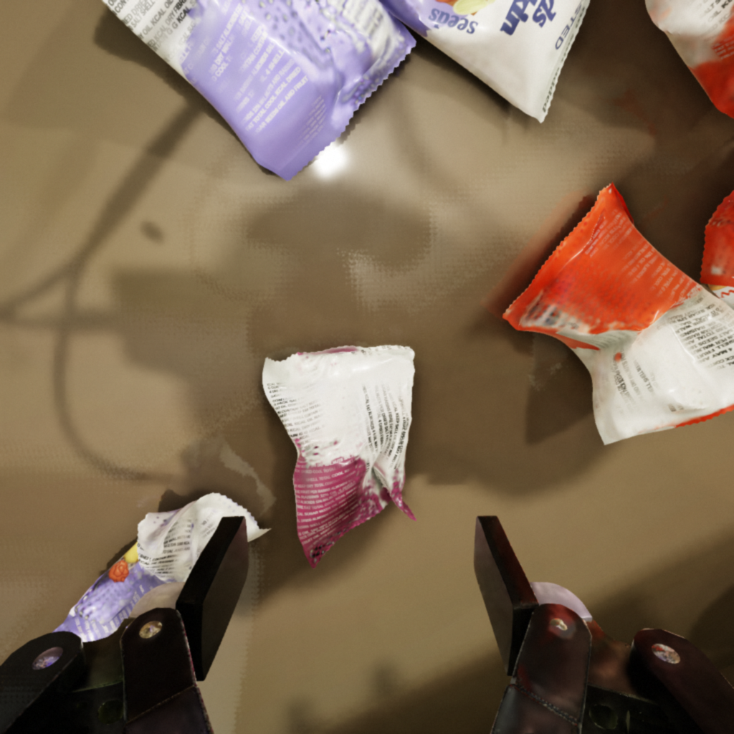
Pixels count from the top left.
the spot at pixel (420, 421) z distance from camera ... 0.220 metres
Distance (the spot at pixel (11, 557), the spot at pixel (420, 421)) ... 0.247 metres
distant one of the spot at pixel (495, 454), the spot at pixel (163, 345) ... The spot at pixel (495, 454)
